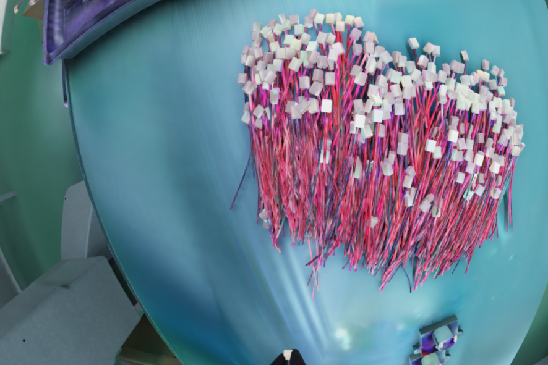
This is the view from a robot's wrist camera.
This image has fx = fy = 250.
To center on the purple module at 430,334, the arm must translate right.
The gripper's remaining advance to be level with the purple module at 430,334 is 51 millimetres.
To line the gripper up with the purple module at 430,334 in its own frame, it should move 111 millimetres to the right and 30 millimetres down.
